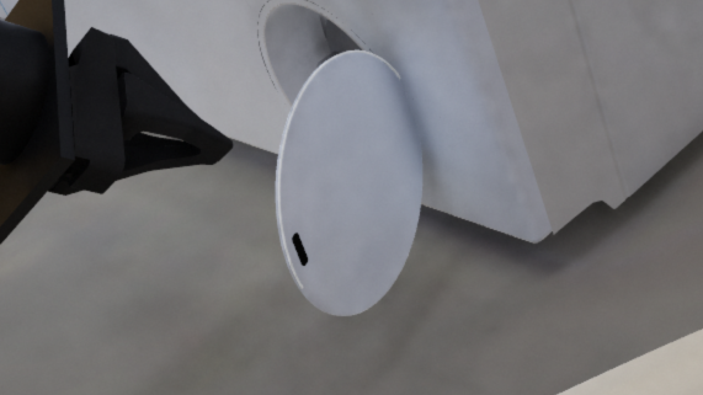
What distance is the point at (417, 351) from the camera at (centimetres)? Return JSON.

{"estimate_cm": 52.7}

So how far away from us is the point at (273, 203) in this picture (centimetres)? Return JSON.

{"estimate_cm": 67.9}

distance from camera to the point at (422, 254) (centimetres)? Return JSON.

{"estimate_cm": 58.7}

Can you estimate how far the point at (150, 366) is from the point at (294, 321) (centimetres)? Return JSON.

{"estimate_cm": 7.6}

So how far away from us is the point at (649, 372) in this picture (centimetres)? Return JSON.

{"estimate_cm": 22.8}

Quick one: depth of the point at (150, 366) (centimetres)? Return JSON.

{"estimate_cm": 58.7}

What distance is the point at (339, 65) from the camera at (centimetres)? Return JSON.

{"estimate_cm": 47.5}

